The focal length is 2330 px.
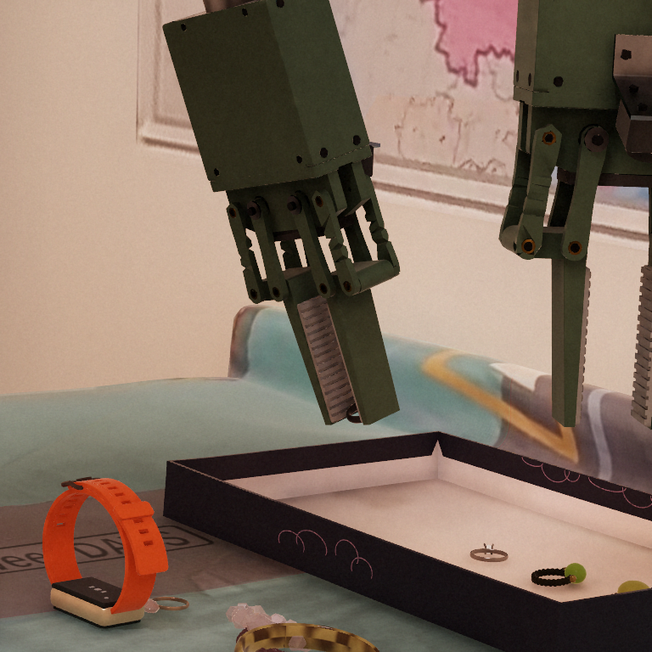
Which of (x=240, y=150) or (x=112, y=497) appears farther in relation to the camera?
(x=240, y=150)

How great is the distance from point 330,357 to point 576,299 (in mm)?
291

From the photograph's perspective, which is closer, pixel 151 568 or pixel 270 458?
pixel 151 568

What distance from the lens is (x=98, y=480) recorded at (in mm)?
1056

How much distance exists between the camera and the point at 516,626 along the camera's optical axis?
102.7cm

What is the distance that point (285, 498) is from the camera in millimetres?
1294

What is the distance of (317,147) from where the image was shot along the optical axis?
118.0cm

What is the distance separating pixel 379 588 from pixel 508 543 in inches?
5.46

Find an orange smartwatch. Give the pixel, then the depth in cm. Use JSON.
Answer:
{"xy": [118, 497], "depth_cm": 104.0}

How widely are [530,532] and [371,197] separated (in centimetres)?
20.1

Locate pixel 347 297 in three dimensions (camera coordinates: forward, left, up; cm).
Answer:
(121.7, -1.1, 1.5)

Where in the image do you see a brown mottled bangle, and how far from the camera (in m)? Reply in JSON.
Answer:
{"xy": [267, 636], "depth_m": 1.001}

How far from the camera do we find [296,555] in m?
1.152

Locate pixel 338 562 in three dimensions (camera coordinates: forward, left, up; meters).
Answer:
(1.125, -0.006, -0.114)

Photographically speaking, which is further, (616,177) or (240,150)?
(240,150)

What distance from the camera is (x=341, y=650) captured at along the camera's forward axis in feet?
3.297

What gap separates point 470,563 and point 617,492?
10.9 cm

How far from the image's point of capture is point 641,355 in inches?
39.68

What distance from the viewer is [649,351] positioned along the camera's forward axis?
3.257ft
